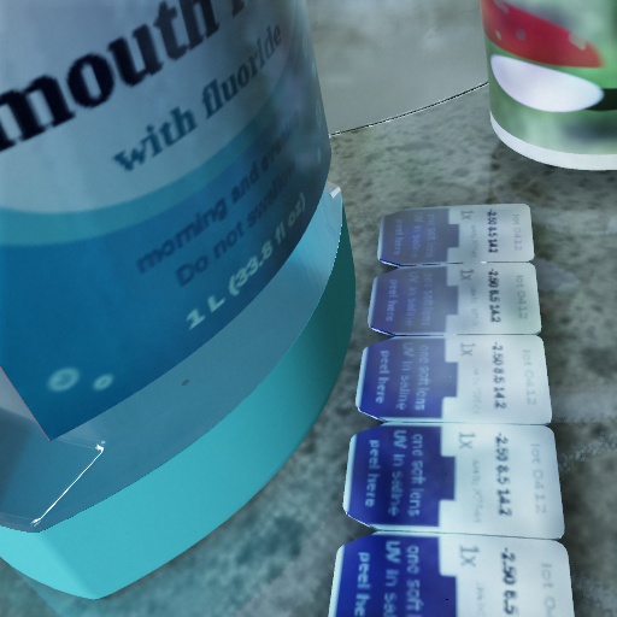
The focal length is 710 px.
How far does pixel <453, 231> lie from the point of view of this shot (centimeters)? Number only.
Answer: 22.5
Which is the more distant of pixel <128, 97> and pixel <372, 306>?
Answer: pixel <372, 306>
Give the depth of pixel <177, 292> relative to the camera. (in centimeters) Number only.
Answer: 12.6
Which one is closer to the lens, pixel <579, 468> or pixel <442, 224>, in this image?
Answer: pixel <579, 468>
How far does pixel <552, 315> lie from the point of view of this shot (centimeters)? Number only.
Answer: 20.2
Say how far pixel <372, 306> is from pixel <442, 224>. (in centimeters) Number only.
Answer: 4.2
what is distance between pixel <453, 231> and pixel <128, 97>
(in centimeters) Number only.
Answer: 14.3
